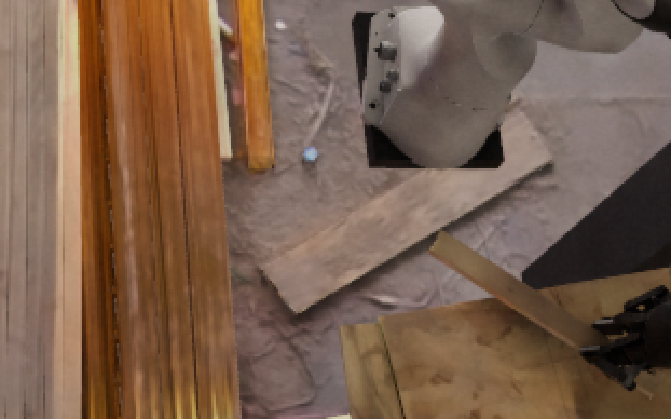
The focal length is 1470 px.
line length the wooden plank seen at (372, 227) to the surface at (130, 87) ... 0.50 meters.
distance to the wooden plank seen at (372, 227) minus distance to the pale wooden strip seen at (555, 320) ... 0.94 meters.
lens-to-surface at (454, 294) distance ... 2.67 meters.
straight-line distance the pale wooden strip seen at (555, 320) to the surface at (499, 225) ... 1.02 meters.
camera depth of the surface at (130, 87) ... 2.56 meters.
depth order the surface at (544, 331) vs the surface at (33, 26) - farther ... The surface at (33, 26).
straight-line distance the surface at (544, 331) to the surface at (454, 294) ... 0.90 meters.
